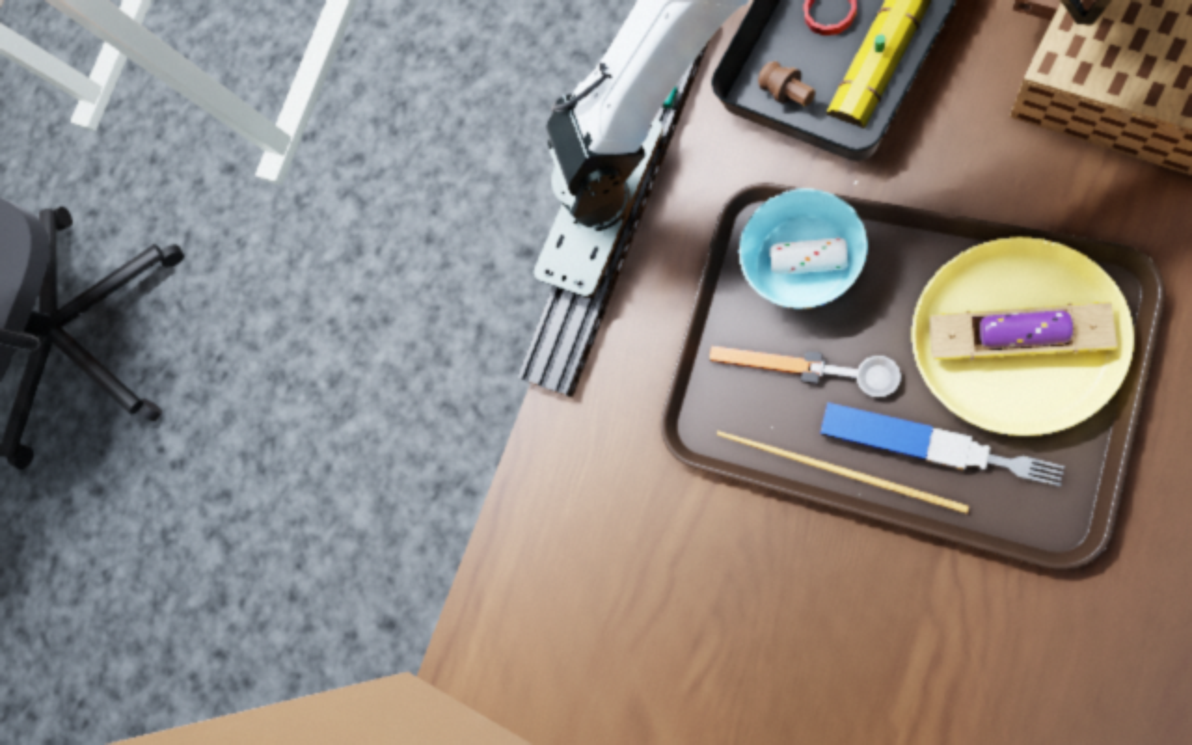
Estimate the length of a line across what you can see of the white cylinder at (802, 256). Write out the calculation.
Physical span: about 7.2 cm
Endpoints: (771, 259), (847, 253)
Span in the image = sqrt((847 - 771)^2 + (259 - 253)^2) = 76 px
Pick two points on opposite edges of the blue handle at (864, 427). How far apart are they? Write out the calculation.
Physical span: about 9.6 cm
Endpoints: (823, 418), (929, 443)
Span in the image = sqrt((929 - 823)^2 + (443 - 418)^2) = 109 px
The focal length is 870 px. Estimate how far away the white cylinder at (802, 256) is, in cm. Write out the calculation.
Depth = focal length * physical span / span in the image = 870 * 7.2 / 76 = 82.4 cm
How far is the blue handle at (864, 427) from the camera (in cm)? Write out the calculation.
Depth = focal length * physical span / span in the image = 870 * 9.6 / 109 = 76.6 cm
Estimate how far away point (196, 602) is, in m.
1.862
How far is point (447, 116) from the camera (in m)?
1.926
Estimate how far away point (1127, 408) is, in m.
0.764
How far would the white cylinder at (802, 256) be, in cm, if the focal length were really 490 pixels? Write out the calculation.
Depth = focal length * physical span / span in the image = 490 * 7.2 / 76 = 46.4 cm
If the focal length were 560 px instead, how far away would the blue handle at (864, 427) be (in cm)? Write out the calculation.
Depth = focal length * physical span / span in the image = 560 * 9.6 / 109 = 49.3 cm
